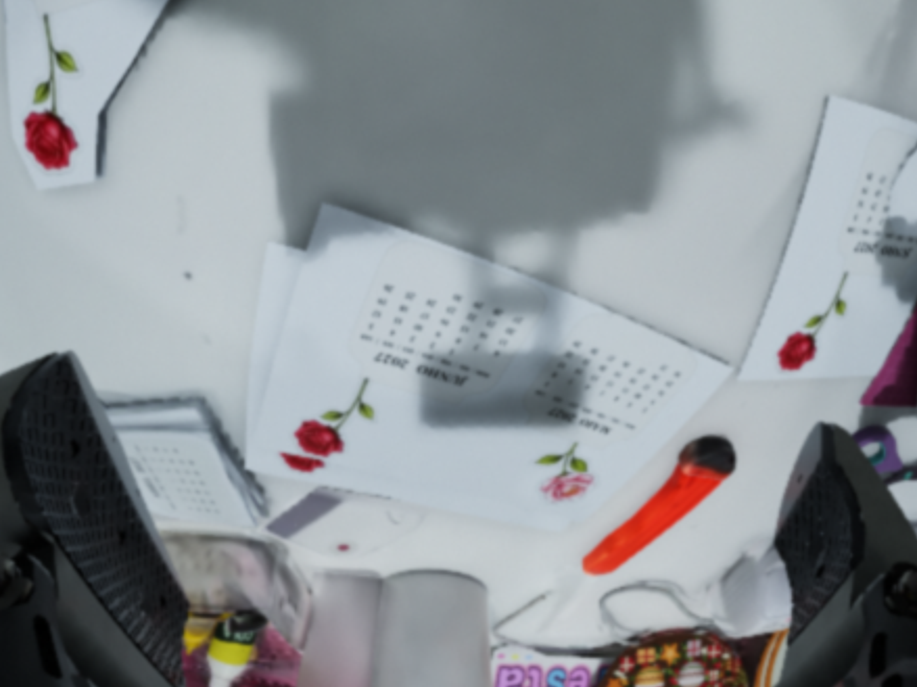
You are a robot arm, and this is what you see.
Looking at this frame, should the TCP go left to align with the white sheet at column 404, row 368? yes
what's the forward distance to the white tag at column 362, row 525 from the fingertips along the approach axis around 5.8 inches
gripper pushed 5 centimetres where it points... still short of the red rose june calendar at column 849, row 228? yes
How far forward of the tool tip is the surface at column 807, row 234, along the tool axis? around 4.4 inches
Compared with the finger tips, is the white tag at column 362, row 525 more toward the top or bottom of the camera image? bottom
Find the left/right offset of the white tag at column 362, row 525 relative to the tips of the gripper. 2.3 inches left
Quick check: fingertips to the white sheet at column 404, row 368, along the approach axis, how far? around 4.9 inches
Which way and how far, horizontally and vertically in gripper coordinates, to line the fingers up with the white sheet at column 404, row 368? 0.9 inches left, then 2.7 inches down
